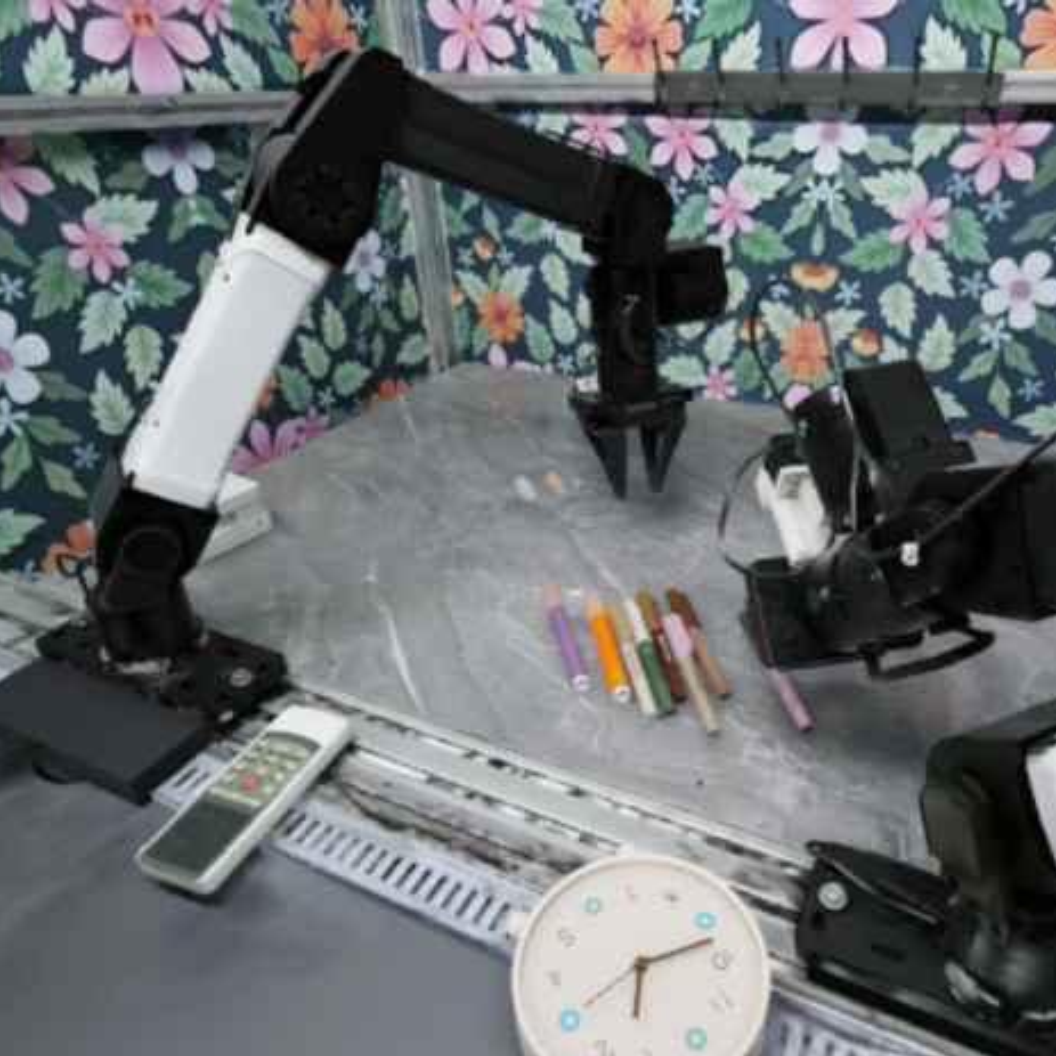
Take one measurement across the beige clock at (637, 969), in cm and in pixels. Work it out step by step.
True size ~ 12.3 cm
Edge pixels: (513, 969), (770, 969)
Apparent size = 770 - 513 = 257 px
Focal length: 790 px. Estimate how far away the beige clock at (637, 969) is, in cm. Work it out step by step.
Distance = focal length * true size / apparent size = 790 * 12.3 / 257 = 37.8 cm
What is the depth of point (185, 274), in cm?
91.6
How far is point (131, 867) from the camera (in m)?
0.48
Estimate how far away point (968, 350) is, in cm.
100.4
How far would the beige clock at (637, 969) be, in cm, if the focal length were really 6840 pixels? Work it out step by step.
Distance = focal length * true size / apparent size = 6840 * 12.3 / 257 = 327.4 cm
